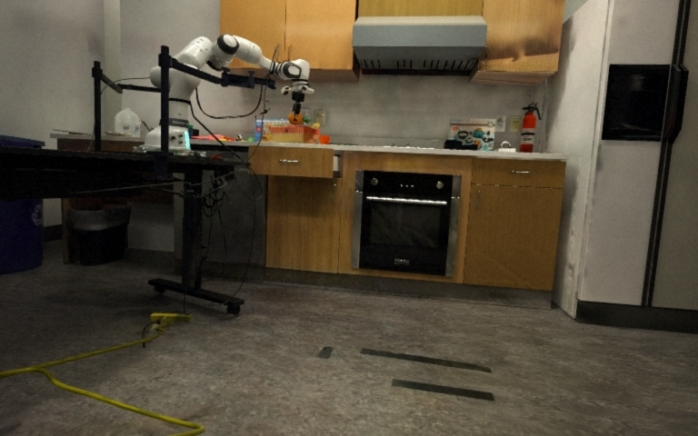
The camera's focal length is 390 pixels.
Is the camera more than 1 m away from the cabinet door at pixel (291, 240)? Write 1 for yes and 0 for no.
1

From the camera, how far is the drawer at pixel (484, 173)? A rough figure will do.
2.2 m

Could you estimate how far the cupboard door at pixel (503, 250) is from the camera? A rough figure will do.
2.2 m

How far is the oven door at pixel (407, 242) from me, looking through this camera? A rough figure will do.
2.3 m

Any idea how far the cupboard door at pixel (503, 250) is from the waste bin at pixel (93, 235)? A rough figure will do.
2.6 m

